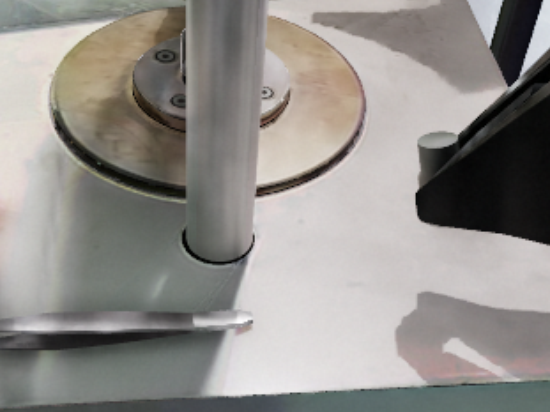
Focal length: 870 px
Query: How far is the spot at pixel (137, 138) from me, looking through this camera?
a: 22 cm b: 36 cm
Result: b: 36 cm
Query: What's the depth of the spot at pixel (99, 126) in this frame?
a: 75 cm b: 37 cm
Result: b: 37 cm
Query: Roughly how far is the spot at pixel (137, 138) from the spot at pixel (533, 198) in the actual scene?
a: 8 cm b: 17 cm
Result: b: 17 cm
Query: For this image, determine the depth of the spot at pixel (513, 191).
a: 53 cm b: 26 cm
Result: b: 26 cm
